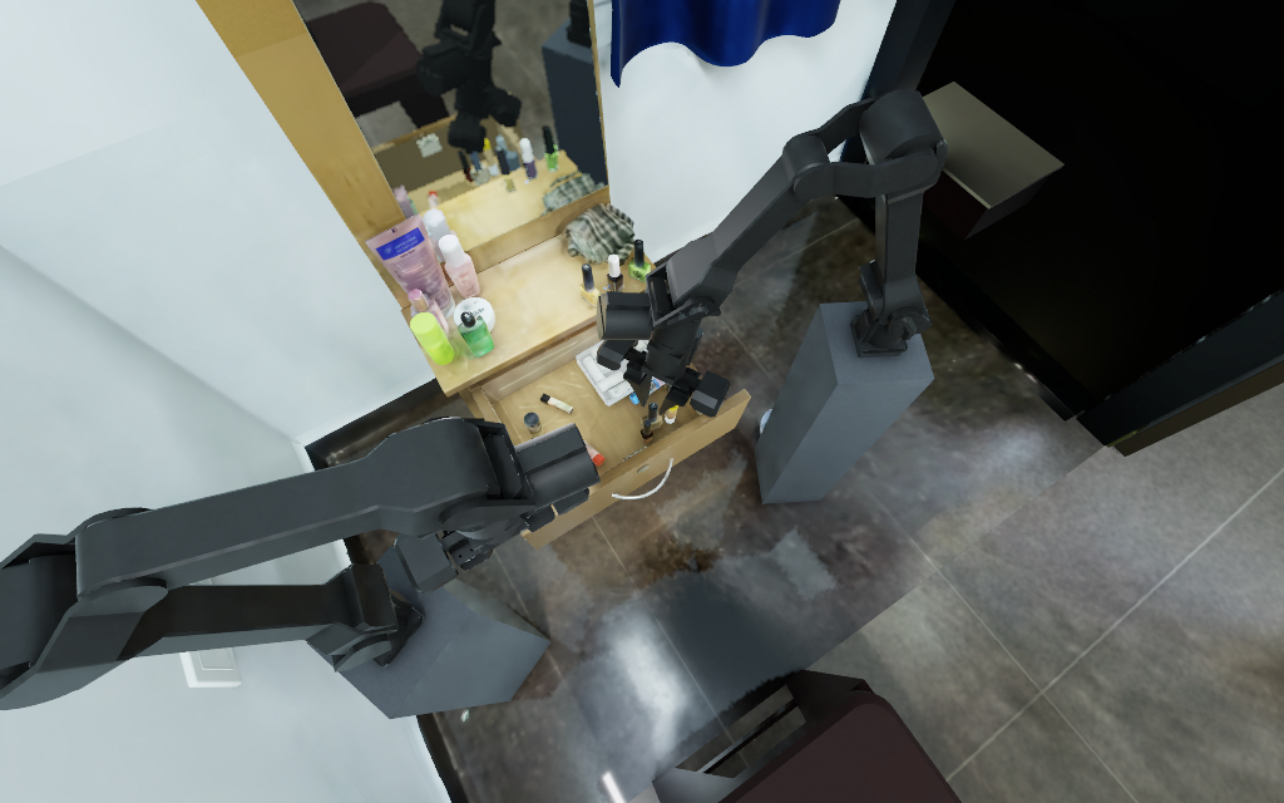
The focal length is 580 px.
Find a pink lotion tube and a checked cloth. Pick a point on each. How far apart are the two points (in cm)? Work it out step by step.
Pink lotion tube: at (404, 259), depth ≈ 76.5 cm
Checked cloth: at (594, 227), depth ≈ 92.1 cm
Gap across the image ≈ 25.6 cm
Depth gap = 92.1 - 76.5 = 15.6 cm
Distance = sqrt(gap across the image^2 + depth gap^2) = sqrt(25.6^2 + 15.6^2) = 30.0 cm
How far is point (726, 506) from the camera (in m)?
1.39
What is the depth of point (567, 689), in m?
1.22
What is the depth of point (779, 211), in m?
0.56
